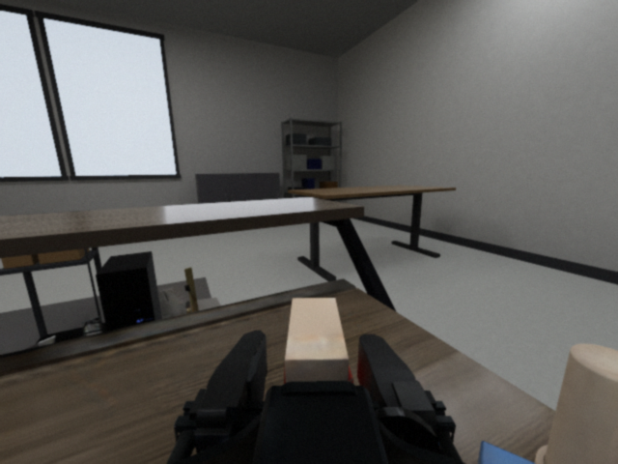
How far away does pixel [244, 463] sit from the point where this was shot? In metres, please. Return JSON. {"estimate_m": 0.08}
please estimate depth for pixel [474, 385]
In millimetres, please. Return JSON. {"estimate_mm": 227}
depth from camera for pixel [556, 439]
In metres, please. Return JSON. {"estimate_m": 0.14}
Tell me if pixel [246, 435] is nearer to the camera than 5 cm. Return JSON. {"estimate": false}
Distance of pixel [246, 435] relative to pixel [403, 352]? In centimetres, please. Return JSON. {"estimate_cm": 24}
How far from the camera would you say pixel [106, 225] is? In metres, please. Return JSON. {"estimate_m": 0.27}
